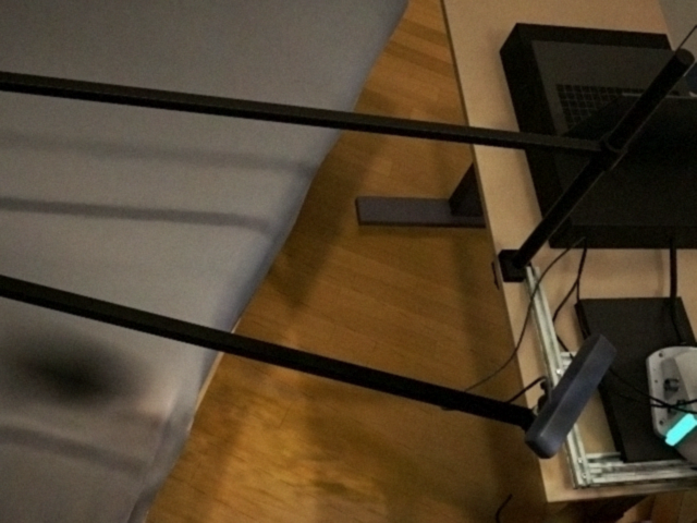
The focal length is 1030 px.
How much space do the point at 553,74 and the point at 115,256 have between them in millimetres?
943

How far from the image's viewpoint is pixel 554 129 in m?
1.99

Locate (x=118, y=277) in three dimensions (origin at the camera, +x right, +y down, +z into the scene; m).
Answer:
(-0.371, 0.025, 1.662)

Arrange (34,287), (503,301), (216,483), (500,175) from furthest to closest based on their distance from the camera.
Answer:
(216,483) > (500,175) > (503,301) > (34,287)

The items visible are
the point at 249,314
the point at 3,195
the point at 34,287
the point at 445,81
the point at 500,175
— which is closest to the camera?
the point at 34,287

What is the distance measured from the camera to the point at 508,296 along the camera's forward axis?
75.35 inches

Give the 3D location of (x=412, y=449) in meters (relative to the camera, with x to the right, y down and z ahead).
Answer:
(0.157, 0.463, 2.544)

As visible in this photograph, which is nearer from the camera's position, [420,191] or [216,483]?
[216,483]

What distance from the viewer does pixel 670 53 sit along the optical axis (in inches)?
85.49

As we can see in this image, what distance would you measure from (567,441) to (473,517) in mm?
794

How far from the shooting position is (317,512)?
2.40 metres

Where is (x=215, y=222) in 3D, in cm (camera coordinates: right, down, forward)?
(-22.7, -6.6, 175.5)

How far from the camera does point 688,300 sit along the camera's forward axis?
2.03 meters

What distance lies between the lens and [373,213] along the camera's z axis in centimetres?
274.9

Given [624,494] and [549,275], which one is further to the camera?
[549,275]

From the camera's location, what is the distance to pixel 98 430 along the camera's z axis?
4.990ft

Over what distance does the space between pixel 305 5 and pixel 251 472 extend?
3.513 ft

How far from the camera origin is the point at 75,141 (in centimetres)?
178.1

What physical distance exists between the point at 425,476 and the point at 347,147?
3.214 feet

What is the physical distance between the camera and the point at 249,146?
6.081 ft

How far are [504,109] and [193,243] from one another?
761 millimetres

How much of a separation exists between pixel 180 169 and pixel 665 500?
1532 mm

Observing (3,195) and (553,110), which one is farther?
(553,110)
